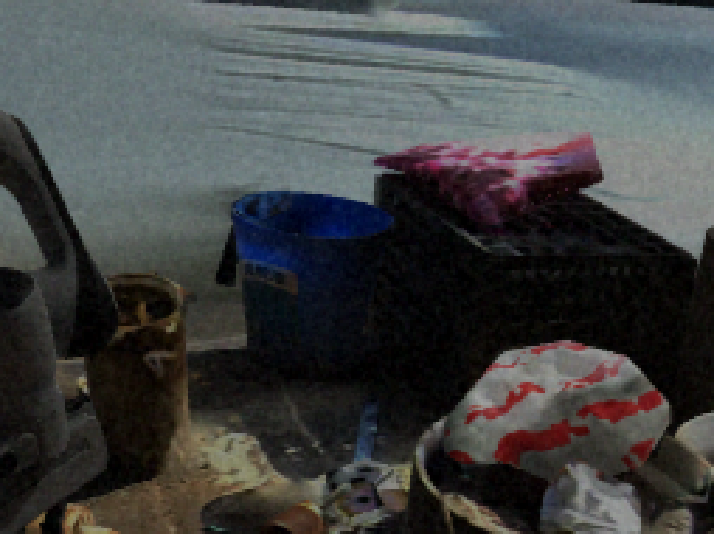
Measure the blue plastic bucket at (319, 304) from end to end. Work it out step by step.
Actual size ≈ 28.1 cm
Edge pixels: (219, 261), (373, 293)
Size in the image = √((373 - 219)² + (293 - 261)²) = 157 px
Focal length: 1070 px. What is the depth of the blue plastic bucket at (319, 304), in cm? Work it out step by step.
Distance = focal length × actual size / size in the image = 1070 × 28.1 / 157 = 191.5 cm
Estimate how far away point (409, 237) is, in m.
1.902
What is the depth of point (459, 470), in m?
1.356
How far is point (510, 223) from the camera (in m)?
1.824
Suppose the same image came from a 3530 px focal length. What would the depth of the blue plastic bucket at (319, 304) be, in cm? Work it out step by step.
Distance = focal length × actual size / size in the image = 3530 × 28.1 / 157 = 631.8 cm
